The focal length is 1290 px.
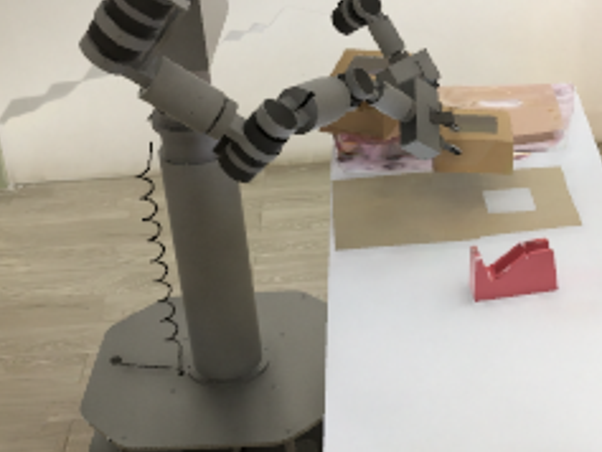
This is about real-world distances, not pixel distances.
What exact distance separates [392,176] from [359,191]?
8.9 cm

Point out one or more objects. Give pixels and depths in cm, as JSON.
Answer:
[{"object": "red tape dispenser", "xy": [532, 260], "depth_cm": 233.8}, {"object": "flat brown box blank", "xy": [372, 201], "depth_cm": 272.5}]

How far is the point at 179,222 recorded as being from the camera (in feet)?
8.913

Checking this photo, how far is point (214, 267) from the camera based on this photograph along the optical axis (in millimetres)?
2754

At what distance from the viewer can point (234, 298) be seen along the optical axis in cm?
280.7

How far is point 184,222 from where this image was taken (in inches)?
106.60

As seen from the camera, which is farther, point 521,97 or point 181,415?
point 521,97

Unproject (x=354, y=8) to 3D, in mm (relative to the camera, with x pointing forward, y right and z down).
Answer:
(2708, 112, -459)

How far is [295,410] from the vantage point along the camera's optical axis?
2.799m

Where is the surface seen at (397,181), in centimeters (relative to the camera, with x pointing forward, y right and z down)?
(278.1, 20.8, -9.6)

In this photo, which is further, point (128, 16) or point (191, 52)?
point (191, 52)

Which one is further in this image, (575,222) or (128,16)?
(575,222)

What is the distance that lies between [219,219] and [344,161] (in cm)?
34.9

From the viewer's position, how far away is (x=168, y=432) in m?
2.778

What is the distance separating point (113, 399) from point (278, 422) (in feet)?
1.279

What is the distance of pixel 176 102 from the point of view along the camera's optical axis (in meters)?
2.159

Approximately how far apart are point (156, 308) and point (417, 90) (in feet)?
3.343

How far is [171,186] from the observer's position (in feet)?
8.787
